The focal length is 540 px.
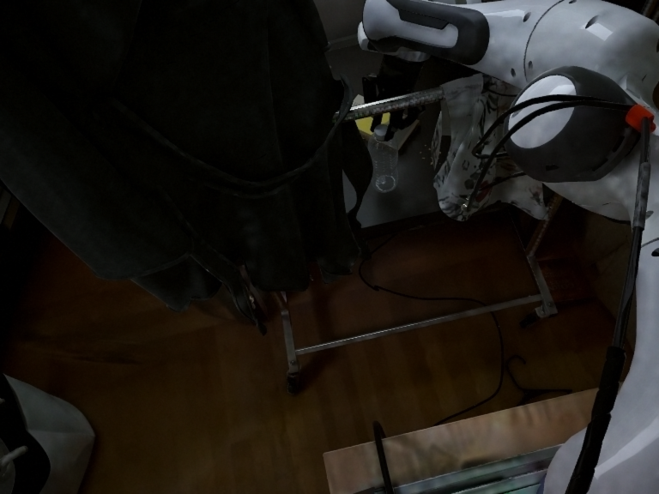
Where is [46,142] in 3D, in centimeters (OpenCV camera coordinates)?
(-24.2, -8.9, 46.3)

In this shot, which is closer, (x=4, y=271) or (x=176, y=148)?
(x=176, y=148)

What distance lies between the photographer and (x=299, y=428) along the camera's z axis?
4.884ft

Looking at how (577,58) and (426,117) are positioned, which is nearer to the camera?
(577,58)

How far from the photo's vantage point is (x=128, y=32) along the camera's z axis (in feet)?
1.44

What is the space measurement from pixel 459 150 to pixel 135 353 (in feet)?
3.90

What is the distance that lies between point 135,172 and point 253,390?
110.0 centimetres

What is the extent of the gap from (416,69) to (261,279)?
17.81 inches

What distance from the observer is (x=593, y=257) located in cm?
150.6

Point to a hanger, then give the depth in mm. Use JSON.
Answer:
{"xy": [539, 392], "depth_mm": 1454}

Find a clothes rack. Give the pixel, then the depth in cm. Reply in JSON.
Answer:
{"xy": [529, 245], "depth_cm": 145.5}

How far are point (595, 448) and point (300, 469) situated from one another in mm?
1275

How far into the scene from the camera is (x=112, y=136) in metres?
0.53

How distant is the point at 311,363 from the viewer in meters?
1.56

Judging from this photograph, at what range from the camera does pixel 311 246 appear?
105.3 cm

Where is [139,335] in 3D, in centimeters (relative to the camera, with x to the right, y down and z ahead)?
(-58.4, 27.3, 166.4)

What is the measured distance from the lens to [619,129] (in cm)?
44.0

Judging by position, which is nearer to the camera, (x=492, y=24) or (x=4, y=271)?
(x=492, y=24)

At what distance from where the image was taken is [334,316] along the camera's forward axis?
1620 mm
